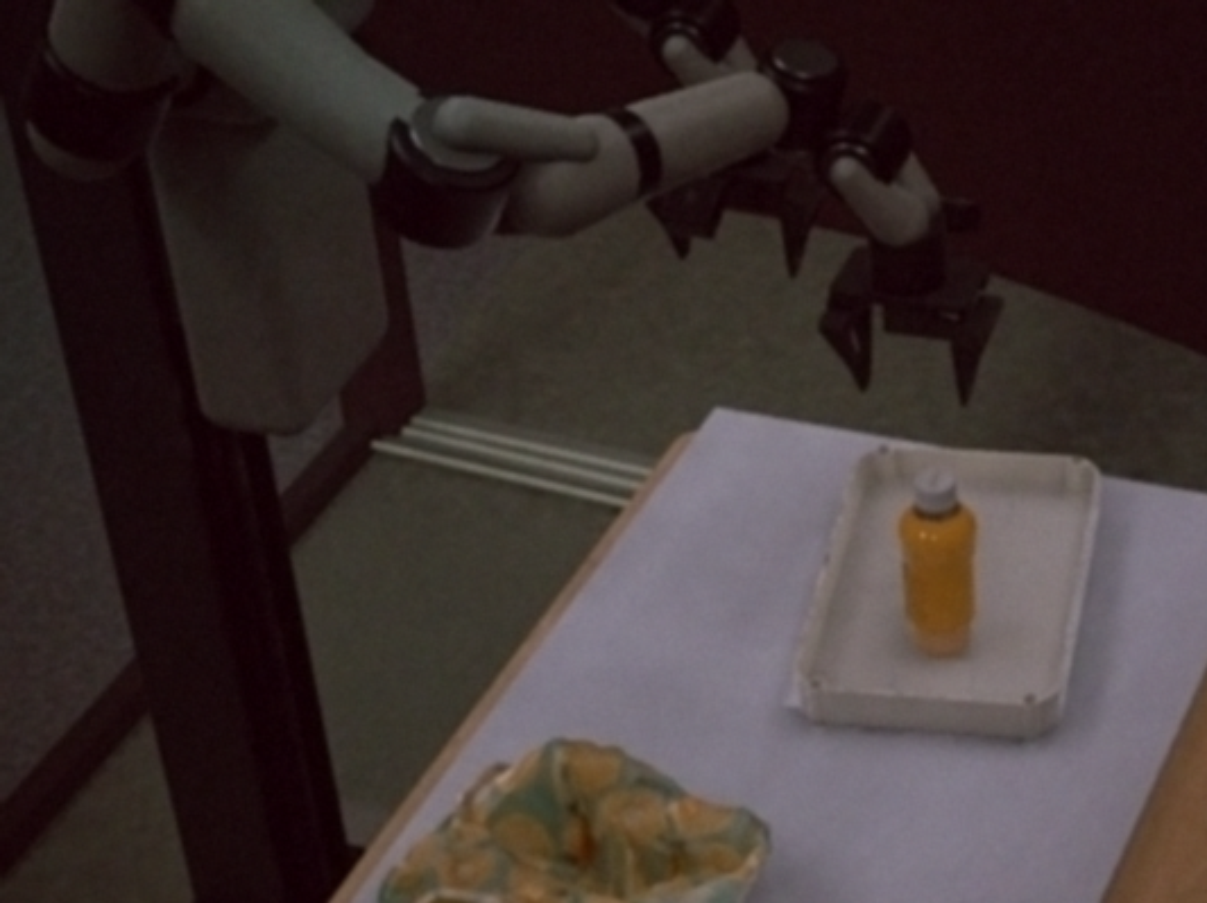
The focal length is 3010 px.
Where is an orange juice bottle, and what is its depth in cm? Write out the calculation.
Location: (945, 628)
Edges: (904, 579), (976, 579)
Apparent size = 976 - 904 = 72 px
Real size ≈ 5.4 cm
Distance = focal length × real size / apparent size = 3010 × 5.4 / 72 = 225.8 cm
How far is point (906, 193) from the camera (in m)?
2.09
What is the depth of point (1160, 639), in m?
2.31
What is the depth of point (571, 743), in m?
2.14
